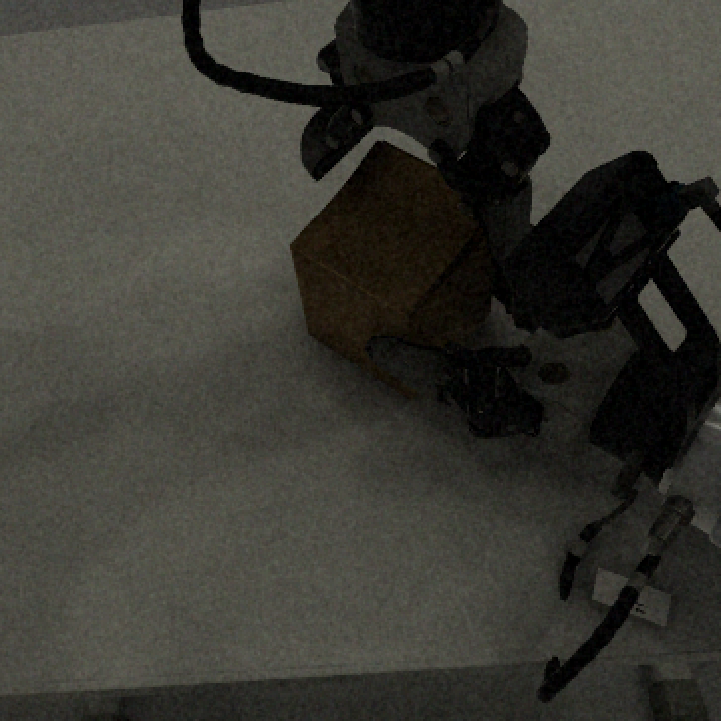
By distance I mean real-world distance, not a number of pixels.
The direct distance between pixel (215,441) and pixel (420,590) works out to 0.143 metres.
The z-distance from the camera to pixel (209,668) is 0.342 metres.
Pixel (153,674) lies at roughly 0.341 metres from the camera.
Judging by eye, pixel (420,590) is 0.358 metres from the camera.
From the camera's viewpoint, the farther of pixel (636,624) and pixel (215,441) is pixel (215,441).
From the viewpoint of this photo, pixel (16,578) is 0.373 metres away.
The z-distance from the camera to pixel (191,507) is 0.391 metres.
